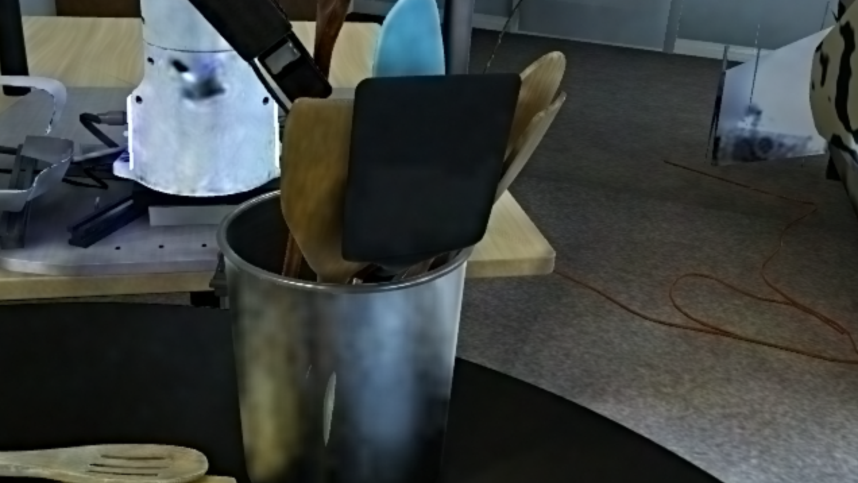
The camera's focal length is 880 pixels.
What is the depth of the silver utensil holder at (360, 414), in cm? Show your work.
Physical size ≈ 12.5 cm
Edge pixels: (233, 346), (451, 378)
Size in pixels = √((451 − 233)² + (378 − 346)²) = 220 px
Distance = focal length × physical size / size in pixels = 880 × 12.5 / 220 = 50.0 cm
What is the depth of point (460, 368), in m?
0.67
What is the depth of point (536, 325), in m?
2.23
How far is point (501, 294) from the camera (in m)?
2.37
